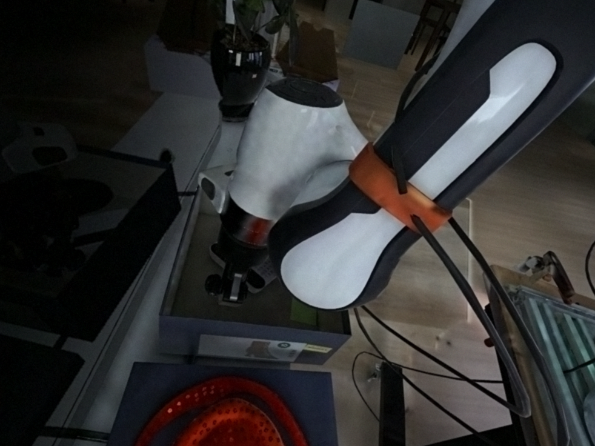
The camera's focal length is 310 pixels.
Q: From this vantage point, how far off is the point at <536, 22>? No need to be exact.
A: 13 centimeters from the camera.
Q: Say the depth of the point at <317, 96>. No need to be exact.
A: 26 centimeters from the camera.
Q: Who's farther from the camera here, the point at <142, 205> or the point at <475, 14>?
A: Looks like the point at <142, 205>.
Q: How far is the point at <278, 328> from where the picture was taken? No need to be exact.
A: Depth: 42 centimeters.
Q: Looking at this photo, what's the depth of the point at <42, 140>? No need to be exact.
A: Its depth is about 22 centimeters.
